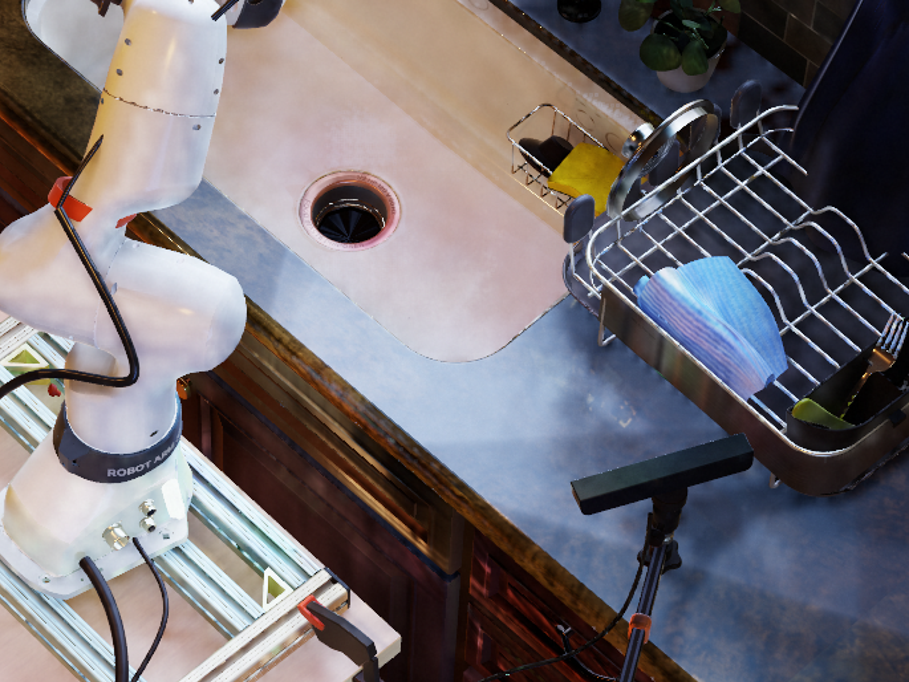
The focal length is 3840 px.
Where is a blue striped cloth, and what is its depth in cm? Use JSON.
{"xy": [690, 297], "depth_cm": 382.6}
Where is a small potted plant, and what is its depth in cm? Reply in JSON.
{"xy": [680, 64], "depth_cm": 410.3}
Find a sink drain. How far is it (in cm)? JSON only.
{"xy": [336, 211], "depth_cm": 445.3}
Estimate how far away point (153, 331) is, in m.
3.637
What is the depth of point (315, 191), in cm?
441.6
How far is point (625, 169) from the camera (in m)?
3.874
